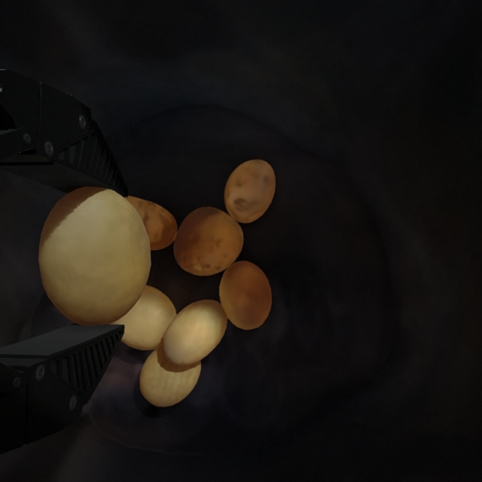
I want to know the distance between the gripper fingertips and the spotted potato at pixel (246, 201). Tell me briefly. The spotted potato at pixel (246, 201) sits 4.7 inches from the gripper's fingertips.
